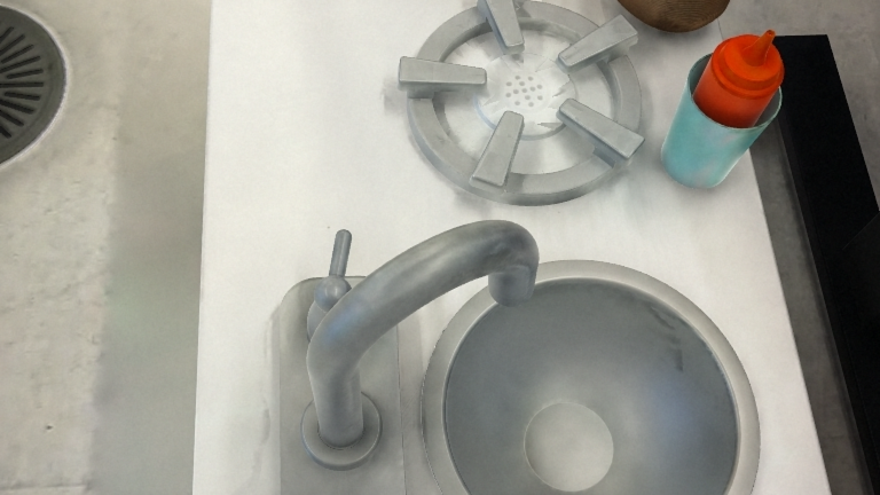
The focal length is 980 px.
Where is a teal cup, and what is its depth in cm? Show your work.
Location: (696, 162)
Edge pixels: (676, 108), (750, 145)
Apparent size = sqrt((750 - 676)^2 + (145 - 108)^2) = 83 px
True size: about 4.2 cm
Distance = focal length * true size / apparent size = 980 * 4.2 / 83 = 49.6 cm
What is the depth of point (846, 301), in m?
0.909
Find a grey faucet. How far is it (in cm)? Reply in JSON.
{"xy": [338, 397], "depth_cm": 37.1}
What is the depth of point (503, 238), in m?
0.342
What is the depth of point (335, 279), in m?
0.431
